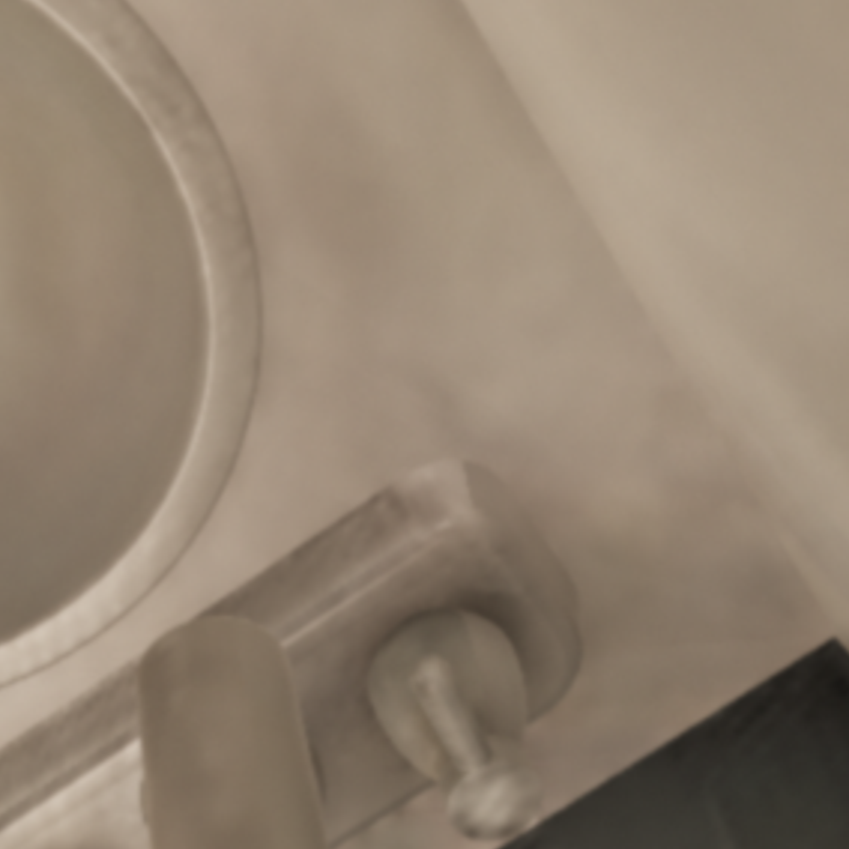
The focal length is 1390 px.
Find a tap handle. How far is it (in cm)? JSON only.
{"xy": [425, 698], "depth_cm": 22.6}
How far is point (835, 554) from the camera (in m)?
0.241
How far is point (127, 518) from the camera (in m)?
0.275
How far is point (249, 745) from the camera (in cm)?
15.3
